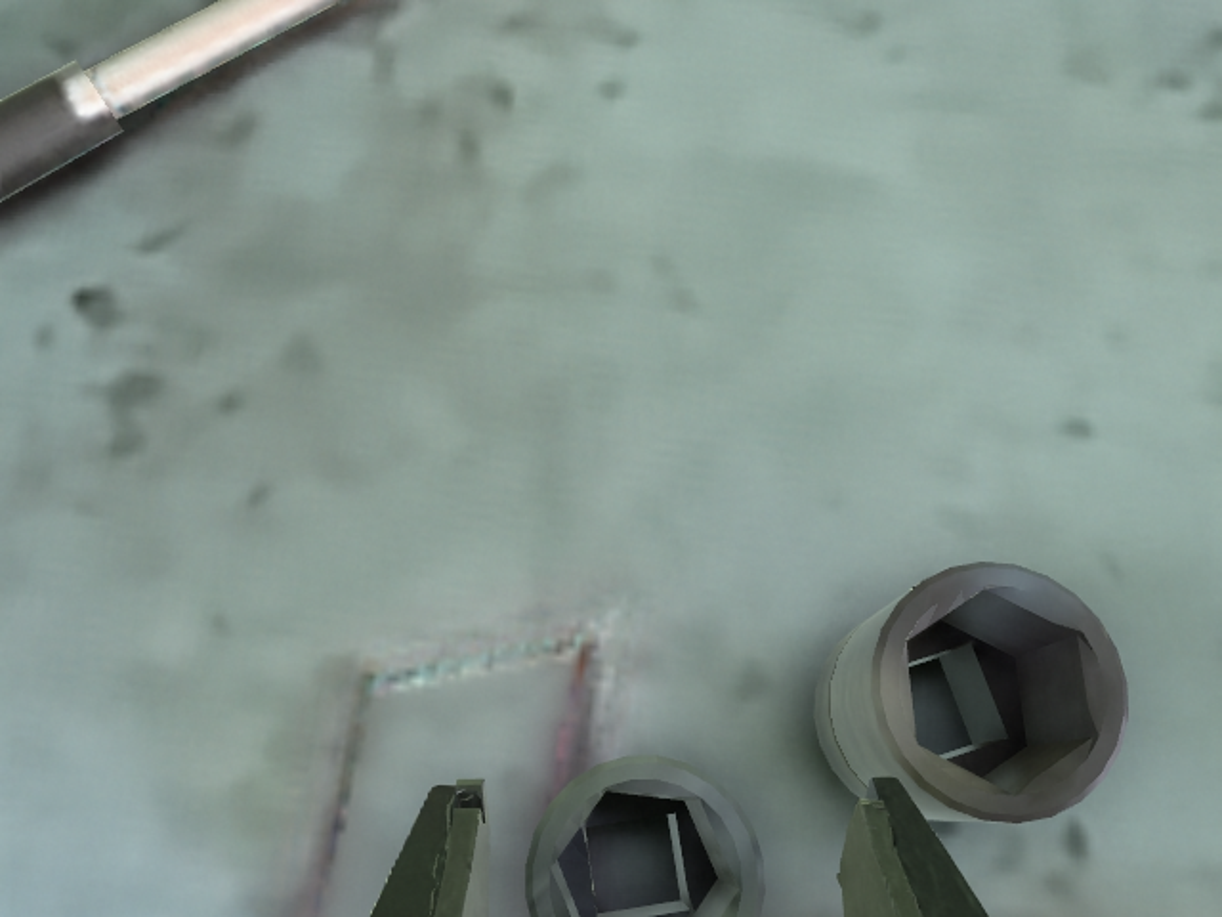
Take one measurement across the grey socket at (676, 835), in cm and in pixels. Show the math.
Actual size ≈ 2.4 cm
Edges: (533, 835), (755, 835)
Apparent size = 755 − 533 = 222 px
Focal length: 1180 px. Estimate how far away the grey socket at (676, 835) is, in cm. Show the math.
Depth = focal length × actual size ÷ apparent size = 1180 × 2.4 ÷ 222 = 12.8 cm
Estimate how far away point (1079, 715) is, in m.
0.133
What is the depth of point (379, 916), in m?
0.100
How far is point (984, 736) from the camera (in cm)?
16.0
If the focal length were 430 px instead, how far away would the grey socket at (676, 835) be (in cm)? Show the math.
Depth = focal length × actual size ÷ apparent size = 430 × 2.4 ÷ 222 = 4.6 cm
